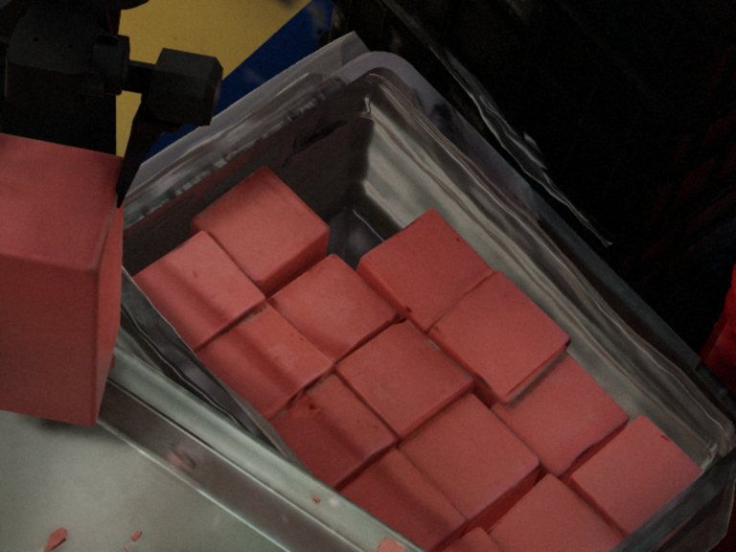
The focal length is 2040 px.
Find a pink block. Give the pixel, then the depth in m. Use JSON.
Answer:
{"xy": [426, 377], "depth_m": 1.757}

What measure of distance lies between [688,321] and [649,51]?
21.74 inches

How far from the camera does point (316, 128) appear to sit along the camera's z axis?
1.856 m

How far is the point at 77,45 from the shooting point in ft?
3.844

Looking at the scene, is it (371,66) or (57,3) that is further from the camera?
(371,66)

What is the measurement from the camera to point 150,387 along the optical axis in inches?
56.94

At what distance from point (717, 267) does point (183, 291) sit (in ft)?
2.699

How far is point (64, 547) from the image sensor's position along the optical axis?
1403 millimetres

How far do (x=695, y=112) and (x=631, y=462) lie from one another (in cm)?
33.8

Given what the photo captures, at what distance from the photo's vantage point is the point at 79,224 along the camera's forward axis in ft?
4.093

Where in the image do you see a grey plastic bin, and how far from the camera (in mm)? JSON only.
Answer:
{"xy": [612, 292], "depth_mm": 1755}

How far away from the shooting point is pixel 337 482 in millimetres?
1692

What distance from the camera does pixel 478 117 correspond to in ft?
7.125

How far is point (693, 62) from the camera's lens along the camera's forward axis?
5.875 feet

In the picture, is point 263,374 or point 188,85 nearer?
point 188,85

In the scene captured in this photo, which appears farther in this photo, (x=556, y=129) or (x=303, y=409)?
(x=556, y=129)

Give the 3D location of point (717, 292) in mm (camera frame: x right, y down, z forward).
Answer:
(401, 19, 2335)

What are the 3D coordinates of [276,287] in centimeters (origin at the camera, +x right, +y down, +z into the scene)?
(-8.1, 1.0, 180.9)

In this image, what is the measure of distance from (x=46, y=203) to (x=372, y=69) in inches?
25.10
